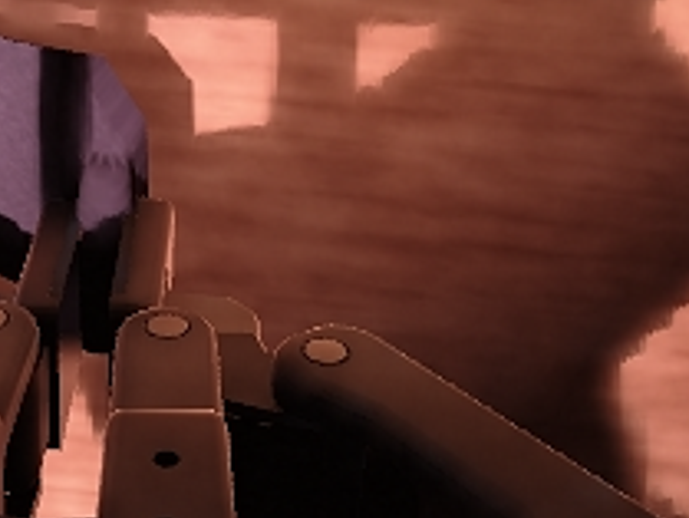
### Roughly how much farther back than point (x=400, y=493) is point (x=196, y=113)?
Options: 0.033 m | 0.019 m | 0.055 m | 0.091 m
0.091 m

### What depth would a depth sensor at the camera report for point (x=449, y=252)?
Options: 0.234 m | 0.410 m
0.234 m

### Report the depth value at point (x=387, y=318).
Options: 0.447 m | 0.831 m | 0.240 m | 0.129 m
0.240 m

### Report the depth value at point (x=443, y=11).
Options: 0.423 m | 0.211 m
0.211 m

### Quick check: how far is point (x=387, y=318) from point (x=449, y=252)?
0.021 m.

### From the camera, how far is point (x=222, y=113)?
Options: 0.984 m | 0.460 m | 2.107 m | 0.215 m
0.215 m

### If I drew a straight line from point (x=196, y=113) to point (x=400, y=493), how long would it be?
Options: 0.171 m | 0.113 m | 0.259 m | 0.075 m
0.113 m

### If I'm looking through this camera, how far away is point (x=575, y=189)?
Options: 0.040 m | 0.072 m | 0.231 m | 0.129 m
0.231 m

